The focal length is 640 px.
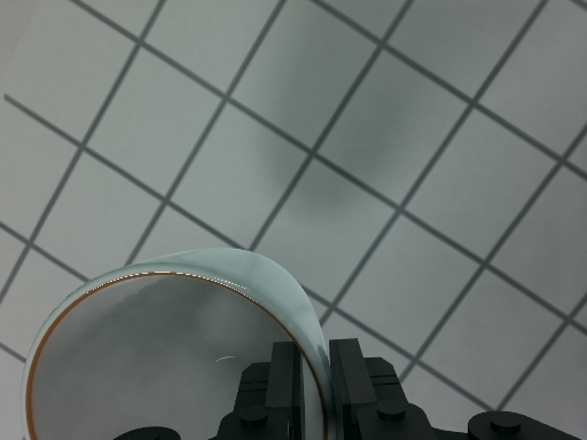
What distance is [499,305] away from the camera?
0.820 ft

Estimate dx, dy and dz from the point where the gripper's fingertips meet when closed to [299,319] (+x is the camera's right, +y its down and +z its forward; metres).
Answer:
(-0.004, -0.018, -0.011)

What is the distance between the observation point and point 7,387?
0.281m

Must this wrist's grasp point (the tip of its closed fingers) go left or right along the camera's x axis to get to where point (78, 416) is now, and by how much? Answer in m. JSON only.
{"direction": "left", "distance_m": 0.060}

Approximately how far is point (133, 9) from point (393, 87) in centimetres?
10.3

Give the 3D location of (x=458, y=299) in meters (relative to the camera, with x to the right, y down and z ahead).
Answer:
(0.064, 0.031, 0.251)

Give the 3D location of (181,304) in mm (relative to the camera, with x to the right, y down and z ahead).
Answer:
(-35, 26, 202)

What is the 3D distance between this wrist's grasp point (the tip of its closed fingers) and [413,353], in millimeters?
115

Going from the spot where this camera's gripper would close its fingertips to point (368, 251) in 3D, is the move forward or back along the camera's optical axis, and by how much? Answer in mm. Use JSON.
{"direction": "forward", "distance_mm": 100}

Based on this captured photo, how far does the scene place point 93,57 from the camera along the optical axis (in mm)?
249

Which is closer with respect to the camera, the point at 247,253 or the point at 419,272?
the point at 247,253

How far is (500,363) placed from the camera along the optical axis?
254 mm

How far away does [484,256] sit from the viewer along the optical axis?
0.247 meters

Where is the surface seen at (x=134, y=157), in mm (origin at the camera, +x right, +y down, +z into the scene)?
(-63, -25, 255)

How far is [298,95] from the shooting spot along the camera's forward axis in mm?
243

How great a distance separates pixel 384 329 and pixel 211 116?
108 mm

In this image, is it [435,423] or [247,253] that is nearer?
[247,253]

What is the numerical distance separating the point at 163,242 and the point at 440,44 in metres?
0.131

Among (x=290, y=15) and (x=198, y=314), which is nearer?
(x=198, y=314)

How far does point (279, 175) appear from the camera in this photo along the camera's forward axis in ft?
0.820

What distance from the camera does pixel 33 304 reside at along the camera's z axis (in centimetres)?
27.2

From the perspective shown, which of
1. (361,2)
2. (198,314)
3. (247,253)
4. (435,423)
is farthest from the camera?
(435,423)

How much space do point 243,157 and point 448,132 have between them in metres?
0.078

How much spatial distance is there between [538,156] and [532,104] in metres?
0.019

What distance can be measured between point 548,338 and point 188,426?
14.5cm

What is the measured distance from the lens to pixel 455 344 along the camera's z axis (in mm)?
255

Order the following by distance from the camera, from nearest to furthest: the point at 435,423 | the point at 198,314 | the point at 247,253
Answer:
the point at 247,253 → the point at 198,314 → the point at 435,423
